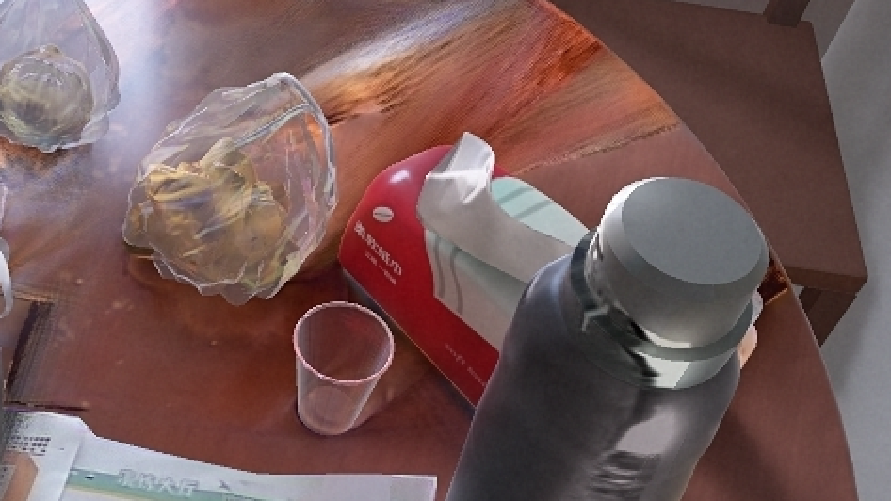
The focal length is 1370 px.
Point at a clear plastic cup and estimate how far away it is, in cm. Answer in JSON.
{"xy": [362, 339], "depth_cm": 85.8}
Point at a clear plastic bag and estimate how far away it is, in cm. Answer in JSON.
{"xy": [29, 70], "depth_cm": 95.1}
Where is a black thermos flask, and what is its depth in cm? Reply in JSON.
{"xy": [594, 481], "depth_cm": 66.6}
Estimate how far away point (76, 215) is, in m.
0.966
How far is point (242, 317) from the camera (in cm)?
92.5
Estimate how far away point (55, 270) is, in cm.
93.4
